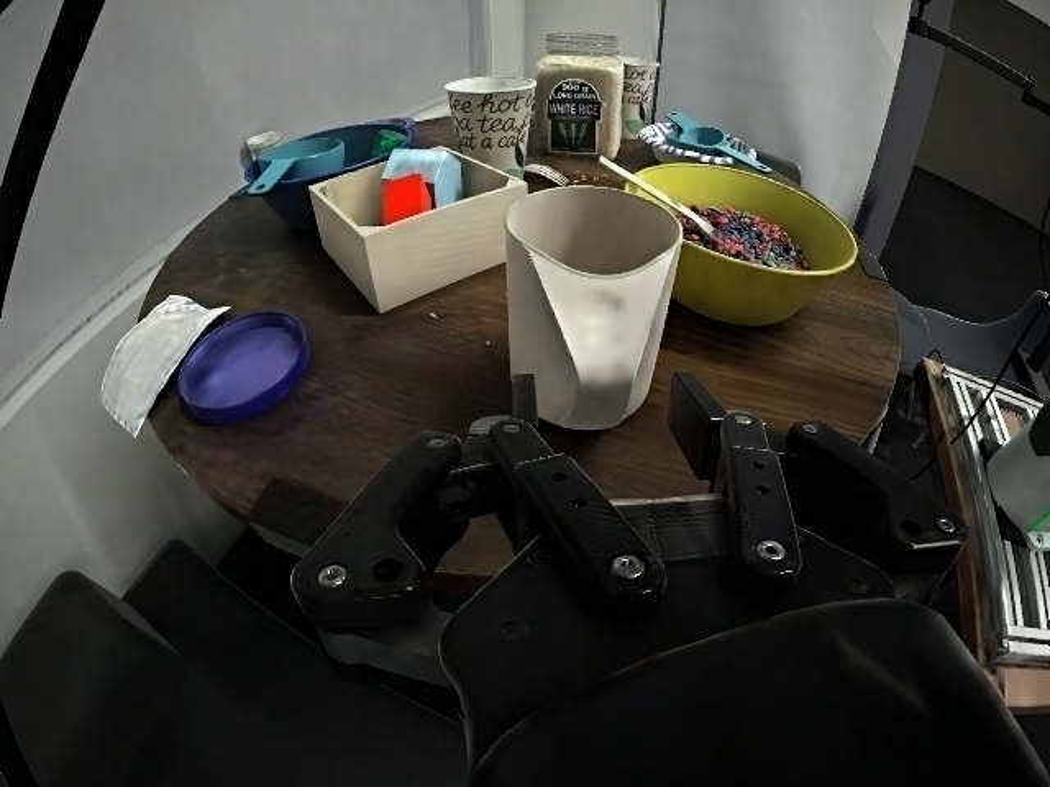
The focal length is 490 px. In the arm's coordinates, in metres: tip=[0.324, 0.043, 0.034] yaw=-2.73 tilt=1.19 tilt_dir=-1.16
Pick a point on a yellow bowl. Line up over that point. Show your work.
Yellow bowl: at (704, 284)
Going straight down, the gripper lands at: (583, 505)
Gap right in the image: about 0.088 m
Gap up in the image: about 0.129 m
Image right, in the arm's axes = (cos(yaw), sin(yaw)) = (cos(-2.73), sin(-2.73)) = (-0.916, -0.400)
Image up, in the arm's axes = (-sin(yaw), cos(yaw)) = (0.400, -0.916)
Move = gap right * image right + gap up * image up = 0.088 * (-0.916, -0.400) + 0.129 * (0.400, -0.916) = (-0.029, -0.153) m
Goal = tip + move = (0.324, 0.043) + (-0.029, -0.153) = (0.295, -0.110) m
Length of the move = sqrt((-0.029)^2 + (-0.153)^2) = 0.156 m
Lined up before the move (within 0.02 m)? 0.156 >= 0.02, so no
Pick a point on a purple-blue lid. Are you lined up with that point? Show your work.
Purple-blue lid: at (255, 350)
Going straight down, the gripper lands at: (583, 505)
Gap right in the image: about -0.211 m
Gap up in the image: about 0.119 m
Image right, in the arm's axes = (cos(yaw), sin(yaw)) = (cos(-2.73), sin(-2.73)) = (-0.916, -0.400)
Image up, in the arm's axes = (-sin(yaw), cos(yaw)) = (0.400, -0.916)
Move = gap right * image right + gap up * image up = -0.211 * (-0.916, -0.400) + 0.119 * (0.400, -0.916) = (0.241, -0.025) m
Goal = tip + move = (0.324, 0.043) + (0.241, -0.025) = (0.565, 0.018) m
Length of the move = sqrt(0.241^2 + (-0.025)^2) = 0.242 m
Lined up (within 0.02 m)? 0.242 >= 0.02, so no
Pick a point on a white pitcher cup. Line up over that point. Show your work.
White pitcher cup: at (601, 282)
Going straight down, the gripper lands at: (583, 505)
Gap right in the image: about 0.003 m
Gap up in the image: about 0.040 m
Image right, in the arm's axes = (cos(yaw), sin(yaw)) = (cos(-2.73), sin(-2.73)) = (-0.916, -0.400)
Image up, in the arm's axes = (-sin(yaw), cos(yaw)) = (0.400, -0.916)
Move = gap right * image right + gap up * image up = 0.003 * (-0.916, -0.400) + 0.040 * (0.400, -0.916) = (0.013, -0.038) m
Goal = tip + move = (0.324, 0.043) + (0.013, -0.038) = (0.337, 0.005) m
Length of the move = sqrt(0.013^2 + (-0.038)^2) = 0.040 m
Lined up before the move (within 0.02 m)? 0.040 >= 0.02, so no
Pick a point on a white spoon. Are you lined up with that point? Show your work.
White spoon: at (686, 213)
Going straight down, the gripper lands at: (583, 505)
Gap right in the image: about 0.097 m
Gap up in the image: about 0.207 m
Image right, in the arm's axes = (cos(yaw), sin(yaw)) = (cos(-2.73), sin(-2.73)) = (-0.916, -0.400)
Image up, in the arm's axes = (-sin(yaw), cos(yaw)) = (0.400, -0.916)
Move = gap right * image right + gap up * image up = 0.097 * (-0.916, -0.400) + 0.207 * (0.400, -0.916) = (-0.006, -0.228) m
Goal = tip + move = (0.324, 0.043) + (-0.006, -0.228) = (0.318, -0.185) m
Length of the move = sqrt((-0.006)^2 + (-0.228)^2) = 0.228 m
Lined up (within 0.02 m)? 0.228 >= 0.02, so no
